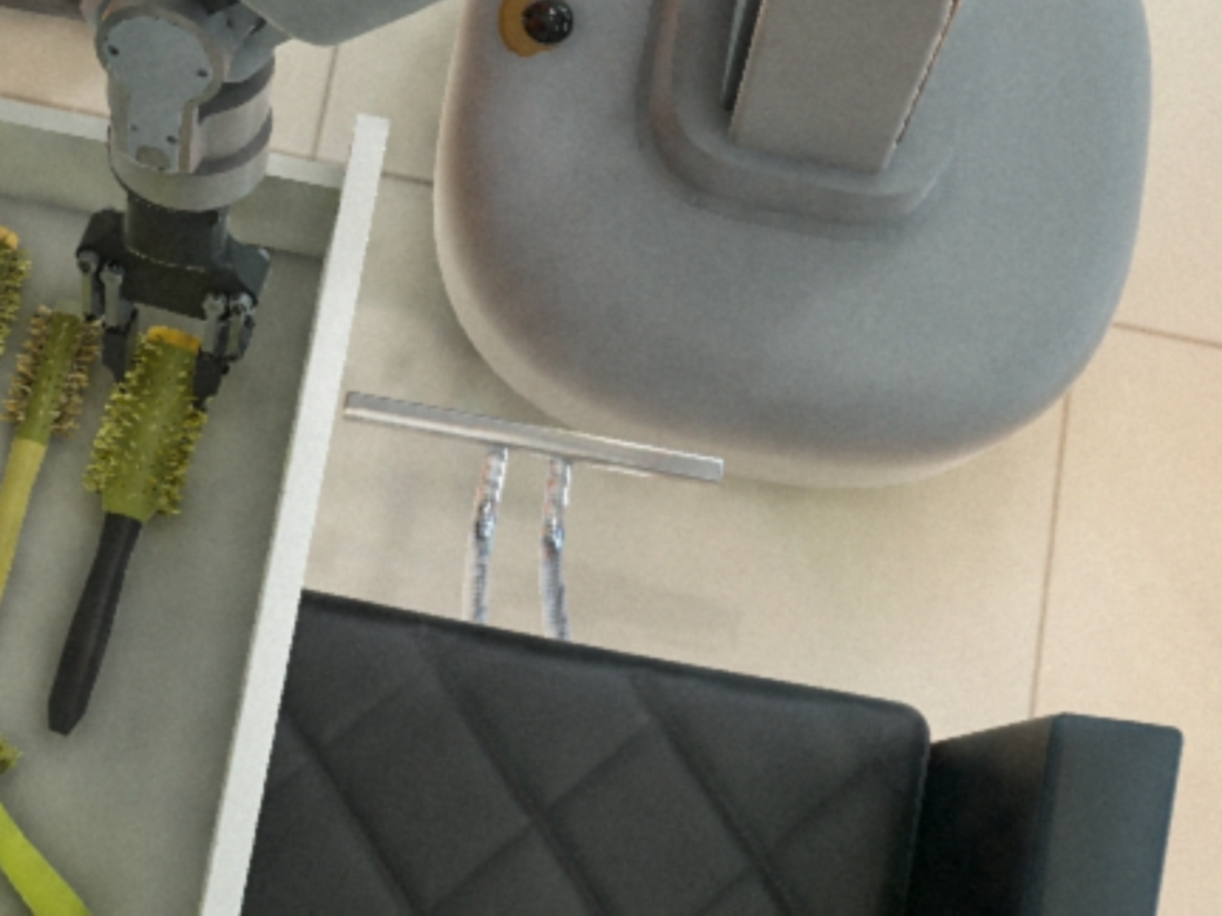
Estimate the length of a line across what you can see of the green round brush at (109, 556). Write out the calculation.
Real span ≈ 21.2 cm
Edge pixels: (51, 731), (184, 332)
Span in the image = sqrt((184 - 51)^2 + (731 - 332)^2) = 421 px
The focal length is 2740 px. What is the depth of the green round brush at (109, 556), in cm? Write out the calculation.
Depth = focal length * real span / span in the image = 2740 * 21.2 / 421 = 138.0 cm
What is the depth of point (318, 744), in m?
1.685
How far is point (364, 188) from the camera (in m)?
1.324
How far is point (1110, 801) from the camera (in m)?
1.487
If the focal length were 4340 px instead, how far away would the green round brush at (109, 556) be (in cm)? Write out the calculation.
Depth = focal length * real span / span in the image = 4340 * 21.2 / 421 = 218.5 cm
